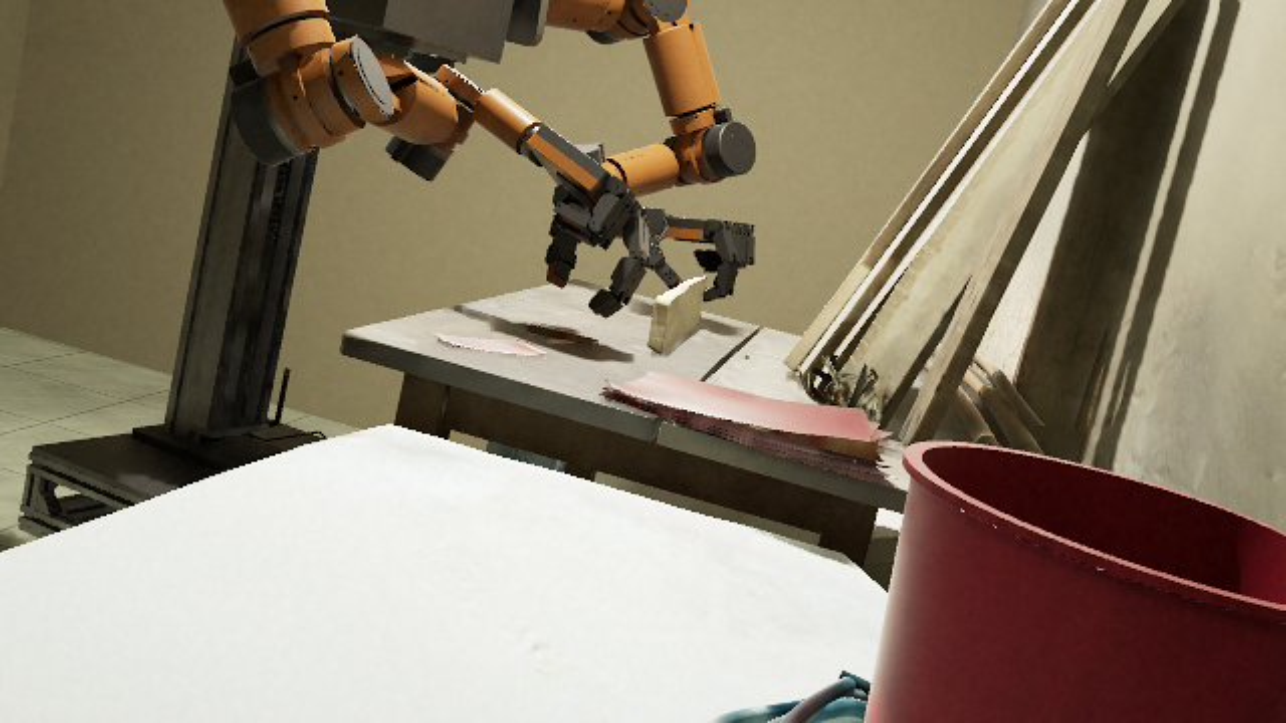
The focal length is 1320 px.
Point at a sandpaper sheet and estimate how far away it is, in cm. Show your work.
Pixel: (828, 424)
Edge pixels: (641, 378), (869, 435)
Apparent size = √((869 − 641)² + (435 − 378)²) = 235 px
Real size ≈ 26.1 cm
Distance = focal length × real size ÷ apparent size = 1320 × 26.1 ÷ 235 = 146.6 cm
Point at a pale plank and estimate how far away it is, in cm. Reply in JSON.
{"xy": [985, 127], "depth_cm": 168.8}
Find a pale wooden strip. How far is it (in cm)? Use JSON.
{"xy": [672, 328], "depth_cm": 182.3}
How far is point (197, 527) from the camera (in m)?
0.941
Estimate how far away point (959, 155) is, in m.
1.747
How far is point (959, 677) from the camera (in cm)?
61.4
